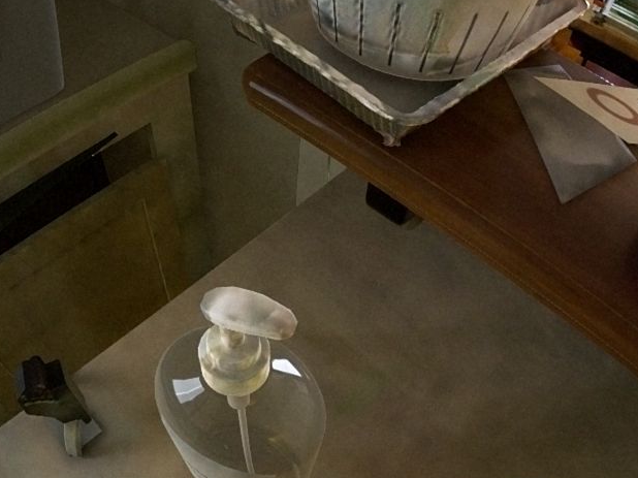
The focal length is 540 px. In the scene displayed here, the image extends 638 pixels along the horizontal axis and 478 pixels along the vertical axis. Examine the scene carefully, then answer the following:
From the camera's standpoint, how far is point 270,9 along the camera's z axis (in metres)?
0.472

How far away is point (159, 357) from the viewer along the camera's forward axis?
1.448 feet

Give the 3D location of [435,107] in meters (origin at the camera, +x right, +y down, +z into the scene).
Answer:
(0.078, -0.085, 0.341)

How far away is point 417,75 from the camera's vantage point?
41.3 cm

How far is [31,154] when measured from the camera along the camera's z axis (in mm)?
622

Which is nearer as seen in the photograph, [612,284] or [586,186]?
[612,284]

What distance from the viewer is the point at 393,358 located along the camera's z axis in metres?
0.461

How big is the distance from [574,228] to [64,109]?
608 mm

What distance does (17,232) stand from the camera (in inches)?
50.37

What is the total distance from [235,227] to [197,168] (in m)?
0.134

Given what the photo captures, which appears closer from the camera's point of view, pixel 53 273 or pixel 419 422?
pixel 419 422

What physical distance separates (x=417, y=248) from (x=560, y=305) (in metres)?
0.216

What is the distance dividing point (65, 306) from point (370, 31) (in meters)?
0.774

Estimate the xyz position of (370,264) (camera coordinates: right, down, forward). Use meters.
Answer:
(0.050, 0.025, 0.521)

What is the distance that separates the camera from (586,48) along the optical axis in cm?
122.0

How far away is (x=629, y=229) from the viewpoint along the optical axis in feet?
1.168

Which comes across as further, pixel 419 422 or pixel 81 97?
pixel 81 97

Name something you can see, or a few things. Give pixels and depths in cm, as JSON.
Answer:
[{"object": "notice", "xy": [635, 107], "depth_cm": 43.9}, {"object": "foil tray", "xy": [280, 8], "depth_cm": 47.9}]
